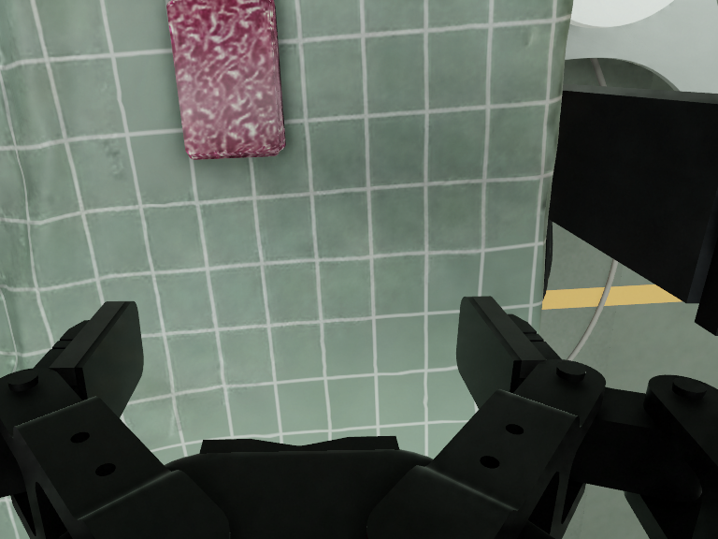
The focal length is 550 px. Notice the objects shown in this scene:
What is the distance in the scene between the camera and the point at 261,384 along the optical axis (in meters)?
0.410

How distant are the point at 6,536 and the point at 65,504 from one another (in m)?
0.501

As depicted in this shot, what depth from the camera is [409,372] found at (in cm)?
42.0

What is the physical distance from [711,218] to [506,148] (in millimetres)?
162

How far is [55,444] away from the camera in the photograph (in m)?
0.072

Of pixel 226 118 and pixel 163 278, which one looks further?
pixel 163 278

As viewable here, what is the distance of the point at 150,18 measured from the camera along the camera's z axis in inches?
12.53

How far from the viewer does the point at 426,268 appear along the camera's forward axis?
391 mm

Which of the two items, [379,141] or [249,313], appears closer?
[379,141]

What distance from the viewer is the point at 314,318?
397 mm

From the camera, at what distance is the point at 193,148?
1.088ft

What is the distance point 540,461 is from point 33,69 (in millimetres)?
351

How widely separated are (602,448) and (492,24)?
298 mm

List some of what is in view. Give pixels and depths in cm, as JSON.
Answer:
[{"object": "pink patterned rectangular block", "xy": [236, 31], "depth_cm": 31.2}]

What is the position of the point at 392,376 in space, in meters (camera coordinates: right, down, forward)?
(0.025, 0.082, 0.420)

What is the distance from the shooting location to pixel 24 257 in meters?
0.350

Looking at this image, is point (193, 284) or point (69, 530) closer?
point (69, 530)

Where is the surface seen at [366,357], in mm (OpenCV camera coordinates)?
(5, 66, 412)
